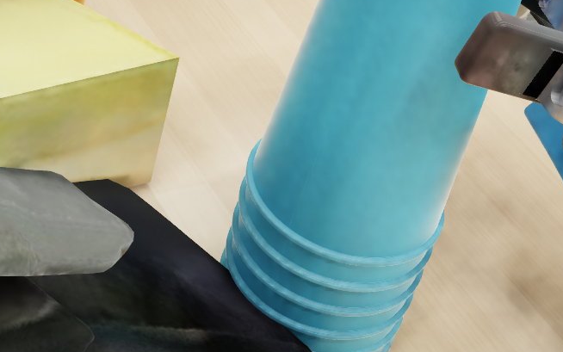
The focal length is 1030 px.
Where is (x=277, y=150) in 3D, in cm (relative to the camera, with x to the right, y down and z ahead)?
(-0.1, -0.9, 35.3)

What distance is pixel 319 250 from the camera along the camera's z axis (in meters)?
0.353

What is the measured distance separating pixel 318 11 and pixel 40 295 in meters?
0.122

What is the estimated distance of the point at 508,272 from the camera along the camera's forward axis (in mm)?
469

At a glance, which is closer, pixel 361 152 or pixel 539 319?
pixel 361 152

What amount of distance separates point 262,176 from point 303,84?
0.043m

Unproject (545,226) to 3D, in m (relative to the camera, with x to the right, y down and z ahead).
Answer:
(0.130, 0.025, 0.501)

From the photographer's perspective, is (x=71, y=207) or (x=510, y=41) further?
(x=71, y=207)

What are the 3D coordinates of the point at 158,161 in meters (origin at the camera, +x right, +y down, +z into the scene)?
(-0.055, -0.007, 0.467)

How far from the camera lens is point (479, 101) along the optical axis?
33.2cm

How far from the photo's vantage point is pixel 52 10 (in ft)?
1.363

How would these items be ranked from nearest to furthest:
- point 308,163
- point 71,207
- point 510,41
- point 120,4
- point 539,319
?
1. point 510,41
2. point 71,207
3. point 308,163
4. point 539,319
5. point 120,4

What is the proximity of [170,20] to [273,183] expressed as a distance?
8.70 inches

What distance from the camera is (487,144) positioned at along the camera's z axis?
1.776ft

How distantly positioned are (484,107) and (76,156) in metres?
0.247

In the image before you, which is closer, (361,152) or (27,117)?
(361,152)

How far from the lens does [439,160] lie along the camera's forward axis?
0.337 metres

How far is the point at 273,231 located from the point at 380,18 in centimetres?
9.5

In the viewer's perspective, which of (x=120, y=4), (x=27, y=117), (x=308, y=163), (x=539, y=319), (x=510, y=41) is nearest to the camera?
(x=510, y=41)

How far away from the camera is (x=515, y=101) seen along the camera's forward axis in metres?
0.581

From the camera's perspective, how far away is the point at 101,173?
0.433 metres

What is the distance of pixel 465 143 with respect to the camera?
0.344m

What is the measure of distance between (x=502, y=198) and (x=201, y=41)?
17.7 cm
